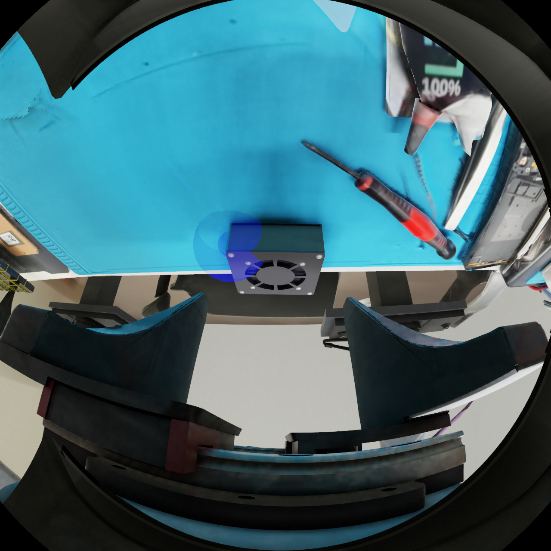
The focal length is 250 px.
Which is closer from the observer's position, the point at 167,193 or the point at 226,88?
the point at 226,88

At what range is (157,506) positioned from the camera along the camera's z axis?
0.018m

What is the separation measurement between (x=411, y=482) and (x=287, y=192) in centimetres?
14.2

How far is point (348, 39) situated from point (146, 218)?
6.45 inches

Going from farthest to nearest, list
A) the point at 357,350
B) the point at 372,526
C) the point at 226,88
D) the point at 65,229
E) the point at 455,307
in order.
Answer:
1. the point at 455,307
2. the point at 65,229
3. the point at 357,350
4. the point at 226,88
5. the point at 372,526

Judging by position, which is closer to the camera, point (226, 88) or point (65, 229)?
point (226, 88)

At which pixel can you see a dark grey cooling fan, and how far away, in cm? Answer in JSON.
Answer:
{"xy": [264, 266], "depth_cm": 16.7}

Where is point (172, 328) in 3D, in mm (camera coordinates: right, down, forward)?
(-47, 24, 103)

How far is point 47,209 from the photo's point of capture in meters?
0.138

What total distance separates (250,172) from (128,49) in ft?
0.305

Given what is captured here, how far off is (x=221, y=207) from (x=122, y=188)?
7.0 cm

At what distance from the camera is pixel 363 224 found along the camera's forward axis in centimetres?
16.1

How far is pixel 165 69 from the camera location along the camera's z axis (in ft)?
0.236

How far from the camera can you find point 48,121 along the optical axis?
0.252ft

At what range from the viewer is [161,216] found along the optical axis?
6.20 inches

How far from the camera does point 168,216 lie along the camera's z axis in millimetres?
157

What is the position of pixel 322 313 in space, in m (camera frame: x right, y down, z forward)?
(0.248, 0.198, 1.264)

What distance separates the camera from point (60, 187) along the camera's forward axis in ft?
0.402
